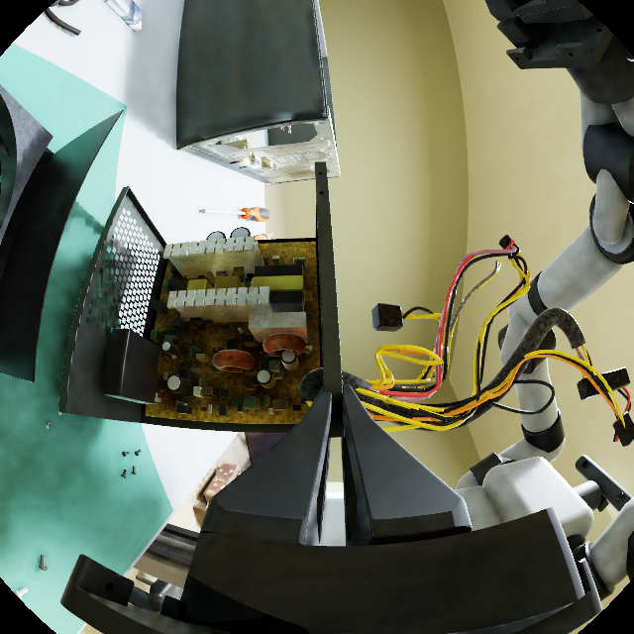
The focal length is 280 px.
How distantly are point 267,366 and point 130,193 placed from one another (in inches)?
6.10

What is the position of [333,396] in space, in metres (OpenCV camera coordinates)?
(0.006, 0.030, 0.102)

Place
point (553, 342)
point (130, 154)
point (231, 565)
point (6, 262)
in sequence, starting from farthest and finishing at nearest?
point (553, 342)
point (130, 154)
point (6, 262)
point (231, 565)

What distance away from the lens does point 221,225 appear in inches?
15.45

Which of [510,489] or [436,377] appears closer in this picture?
[436,377]

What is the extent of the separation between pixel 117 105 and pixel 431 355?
1.020ft

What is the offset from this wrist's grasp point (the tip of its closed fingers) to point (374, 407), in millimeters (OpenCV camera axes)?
(20, 11, 15)

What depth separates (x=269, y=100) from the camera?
0.764ft

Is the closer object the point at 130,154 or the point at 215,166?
the point at 130,154

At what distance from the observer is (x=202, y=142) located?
10.03 inches

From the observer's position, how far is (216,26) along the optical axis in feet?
0.65

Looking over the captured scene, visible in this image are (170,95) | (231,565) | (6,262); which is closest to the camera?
(231,565)

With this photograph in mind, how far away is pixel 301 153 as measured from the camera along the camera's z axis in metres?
0.38

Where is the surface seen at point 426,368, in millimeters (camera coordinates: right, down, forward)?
(77, 36, 186)

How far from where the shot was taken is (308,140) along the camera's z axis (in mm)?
589

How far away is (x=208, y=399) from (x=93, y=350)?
82 millimetres

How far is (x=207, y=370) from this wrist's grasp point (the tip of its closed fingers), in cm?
10.5

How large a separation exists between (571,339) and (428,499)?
8.54 inches

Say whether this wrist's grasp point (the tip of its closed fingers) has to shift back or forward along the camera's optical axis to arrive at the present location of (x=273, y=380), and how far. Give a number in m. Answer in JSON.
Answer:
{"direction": "forward", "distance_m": 0.054}

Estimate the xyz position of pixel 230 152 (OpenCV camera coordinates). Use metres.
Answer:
(-0.115, -0.220, 0.320)

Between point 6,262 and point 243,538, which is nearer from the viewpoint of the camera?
point 243,538

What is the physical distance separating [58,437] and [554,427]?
664 mm

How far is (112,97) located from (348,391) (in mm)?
288

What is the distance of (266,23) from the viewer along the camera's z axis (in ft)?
0.64

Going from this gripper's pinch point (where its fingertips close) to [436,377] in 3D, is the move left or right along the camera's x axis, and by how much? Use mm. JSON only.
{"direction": "right", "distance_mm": 63}

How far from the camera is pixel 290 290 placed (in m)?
0.17

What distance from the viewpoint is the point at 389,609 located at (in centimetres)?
2.6
